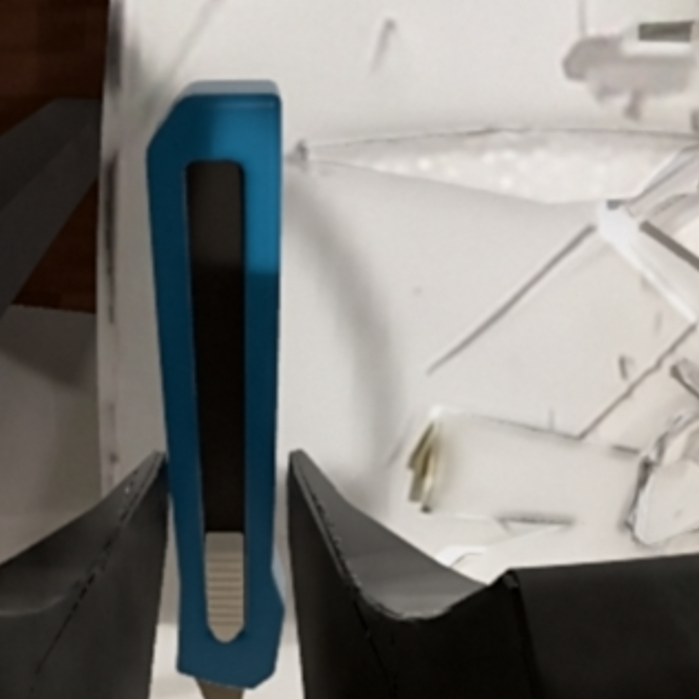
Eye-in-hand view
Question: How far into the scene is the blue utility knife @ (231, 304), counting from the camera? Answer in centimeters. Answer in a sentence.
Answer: From the lens, the blue utility knife @ (231, 304) is about 11.6 cm away.

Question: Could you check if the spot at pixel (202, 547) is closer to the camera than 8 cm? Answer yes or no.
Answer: no

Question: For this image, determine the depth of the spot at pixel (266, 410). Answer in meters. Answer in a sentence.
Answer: The spot at pixel (266, 410) sits 0.124 m from the camera.

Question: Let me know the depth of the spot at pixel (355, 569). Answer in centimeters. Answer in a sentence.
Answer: Relative to the camera, the spot at pixel (355, 569) sits at a depth of 8.2 cm.

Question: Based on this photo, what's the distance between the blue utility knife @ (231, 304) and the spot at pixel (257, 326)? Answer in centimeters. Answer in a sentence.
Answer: The blue utility knife @ (231, 304) and the spot at pixel (257, 326) are 0.6 cm apart.

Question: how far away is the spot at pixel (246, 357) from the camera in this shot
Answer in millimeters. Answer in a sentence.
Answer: The z-distance from the camera to the spot at pixel (246, 357) is 119 mm.

